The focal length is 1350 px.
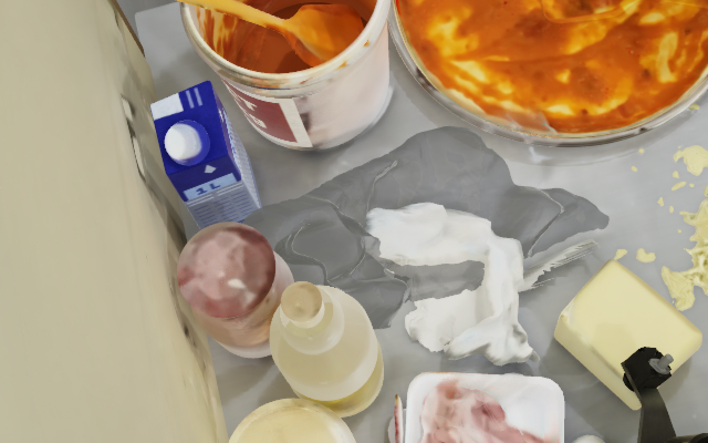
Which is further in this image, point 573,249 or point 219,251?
point 573,249

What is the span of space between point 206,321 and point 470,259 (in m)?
0.243

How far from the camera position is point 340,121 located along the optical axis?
1213mm

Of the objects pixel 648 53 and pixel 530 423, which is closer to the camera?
pixel 530 423

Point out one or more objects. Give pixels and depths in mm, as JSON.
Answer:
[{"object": "crumpled white plastic bag", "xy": [493, 329], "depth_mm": 1165}, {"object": "mottled pink cylinder", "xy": [217, 266], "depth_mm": 1092}]

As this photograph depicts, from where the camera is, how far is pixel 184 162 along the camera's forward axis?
1.087 m

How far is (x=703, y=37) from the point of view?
1.257 metres

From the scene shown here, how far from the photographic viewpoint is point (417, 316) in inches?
47.49

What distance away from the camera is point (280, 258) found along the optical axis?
1147 millimetres

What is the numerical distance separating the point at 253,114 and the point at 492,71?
0.233 m

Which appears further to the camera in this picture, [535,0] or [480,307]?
[535,0]

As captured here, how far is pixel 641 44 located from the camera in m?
1.262

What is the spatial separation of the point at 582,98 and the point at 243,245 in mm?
364

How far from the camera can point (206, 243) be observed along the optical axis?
109.9 centimetres

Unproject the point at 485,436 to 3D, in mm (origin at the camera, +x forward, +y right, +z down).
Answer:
(1129, 110, 180)

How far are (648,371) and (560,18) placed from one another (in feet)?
1.293

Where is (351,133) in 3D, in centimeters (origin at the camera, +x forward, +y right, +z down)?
(125.6, -0.3, -8.2)

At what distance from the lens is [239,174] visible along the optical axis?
1.143 metres
